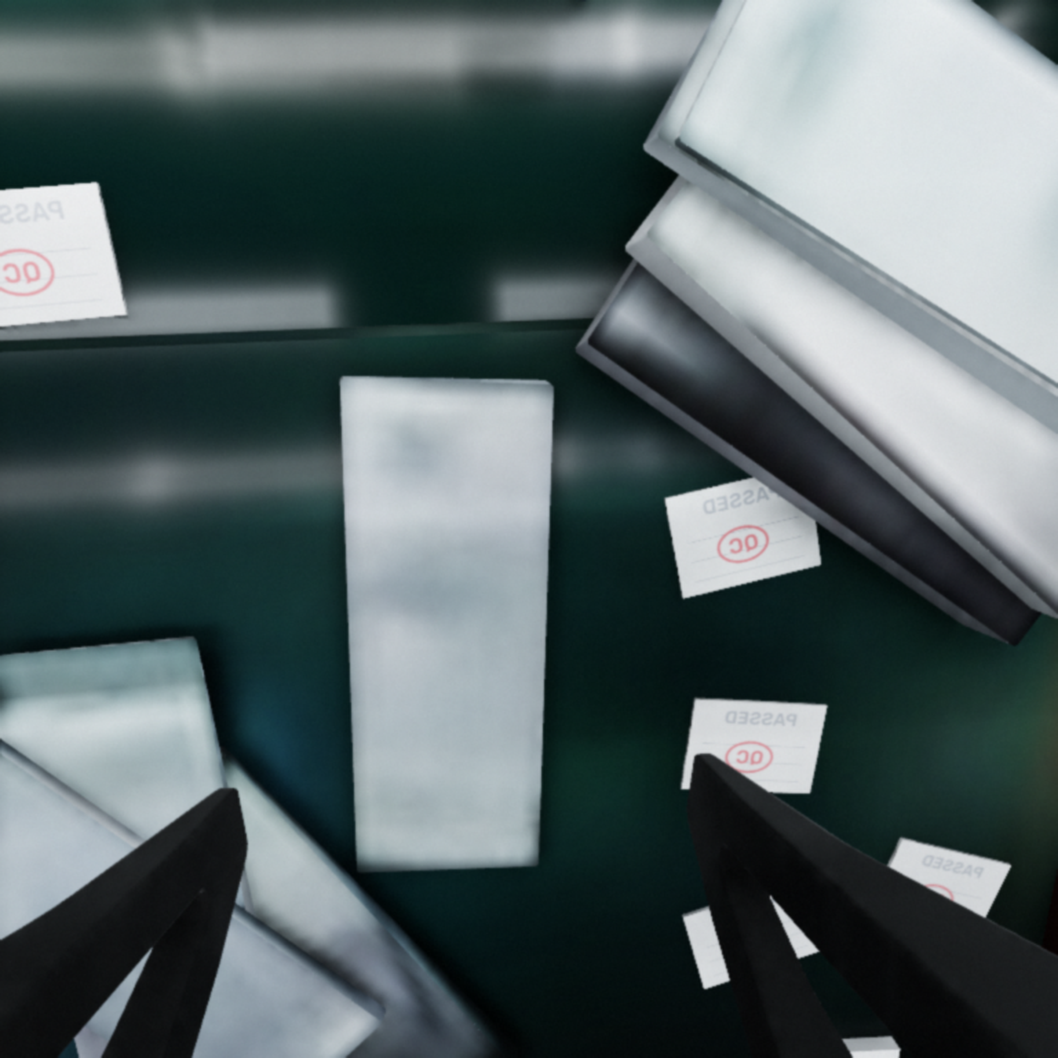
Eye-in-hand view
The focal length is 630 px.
the thin rectangular slab at [436, 469] width across (cm): 6
length (the thin rectangular slab at [436, 469]) (cm): 16
